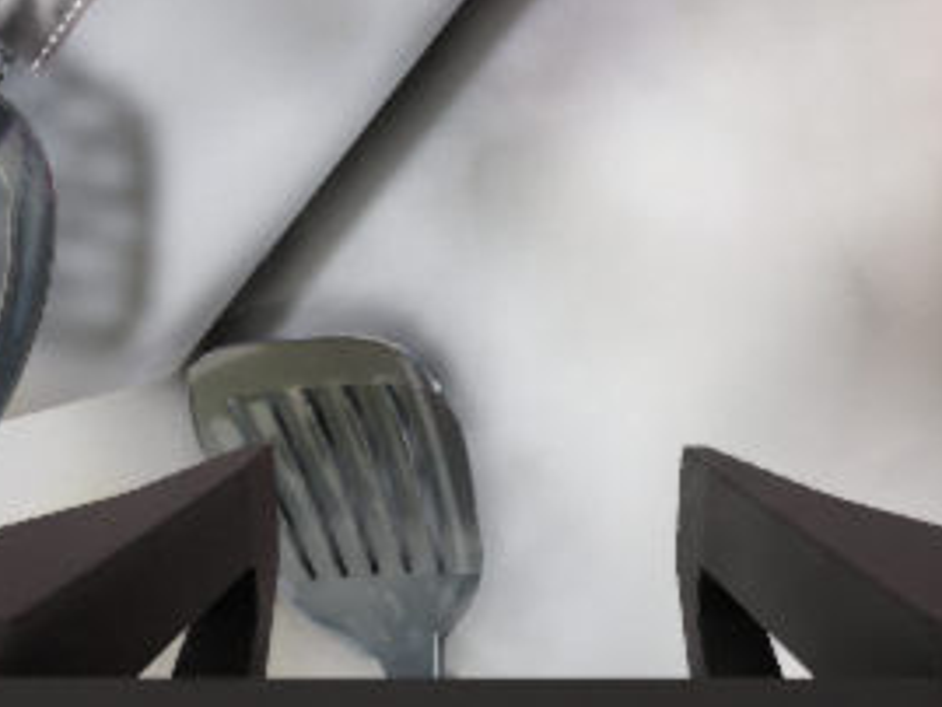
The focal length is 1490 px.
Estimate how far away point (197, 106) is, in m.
0.361
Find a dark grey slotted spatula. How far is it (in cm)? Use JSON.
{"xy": [358, 617], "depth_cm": 48.8}
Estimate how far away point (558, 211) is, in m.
0.480
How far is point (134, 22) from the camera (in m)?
0.304
